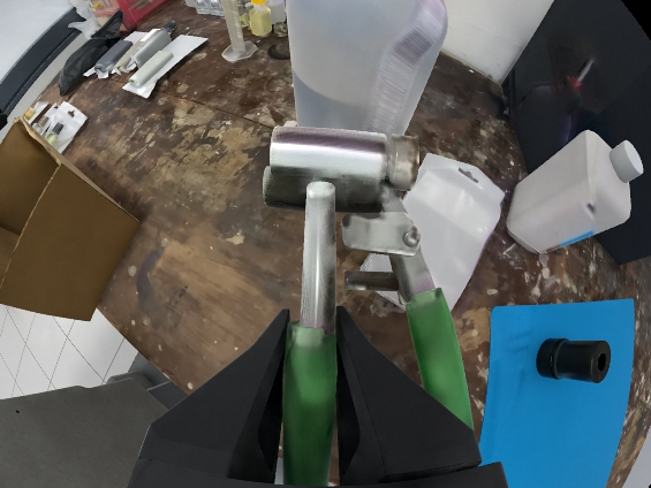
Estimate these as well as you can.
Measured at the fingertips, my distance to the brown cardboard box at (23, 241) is 22.3 centimeters.
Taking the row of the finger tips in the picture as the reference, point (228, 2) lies above it.
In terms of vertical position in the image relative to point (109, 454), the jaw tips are further up.
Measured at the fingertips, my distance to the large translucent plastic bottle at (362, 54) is 11.2 centimeters.
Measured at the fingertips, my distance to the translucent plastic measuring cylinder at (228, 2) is 35.8 centimeters.
